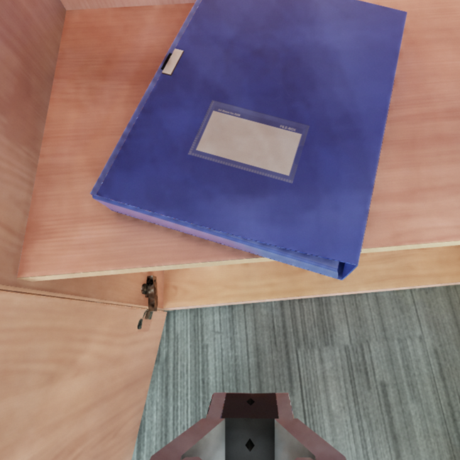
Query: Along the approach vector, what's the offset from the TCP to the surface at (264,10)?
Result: 7.5 in.
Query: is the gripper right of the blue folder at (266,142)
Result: No.
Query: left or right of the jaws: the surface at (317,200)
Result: Right.
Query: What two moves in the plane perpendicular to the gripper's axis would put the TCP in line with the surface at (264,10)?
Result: Right: 0.4 in, up: 12.9 in.
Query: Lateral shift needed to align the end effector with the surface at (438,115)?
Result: Right: 8.3 in.
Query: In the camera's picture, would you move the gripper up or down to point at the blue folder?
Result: Up.
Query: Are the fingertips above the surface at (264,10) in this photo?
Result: No.
